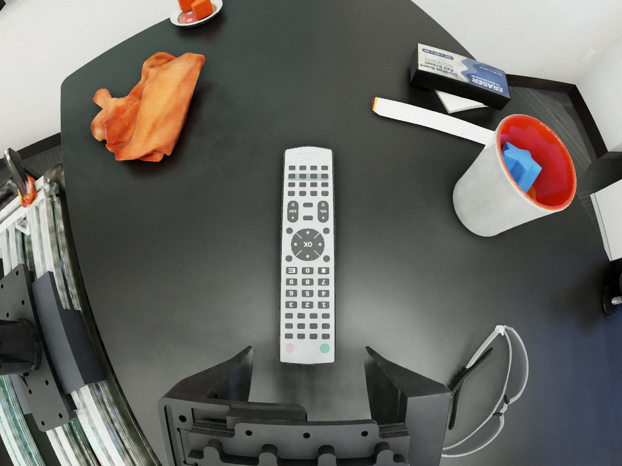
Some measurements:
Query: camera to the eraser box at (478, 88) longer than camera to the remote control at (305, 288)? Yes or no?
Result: Yes
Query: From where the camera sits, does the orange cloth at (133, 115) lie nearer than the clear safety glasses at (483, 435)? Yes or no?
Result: No
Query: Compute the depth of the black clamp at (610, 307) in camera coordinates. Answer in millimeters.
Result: Approximately 265 mm
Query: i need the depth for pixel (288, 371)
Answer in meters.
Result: Approximately 0.264 m
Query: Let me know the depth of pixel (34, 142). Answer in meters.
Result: Approximately 1.205 m
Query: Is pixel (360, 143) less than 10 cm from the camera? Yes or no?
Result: No
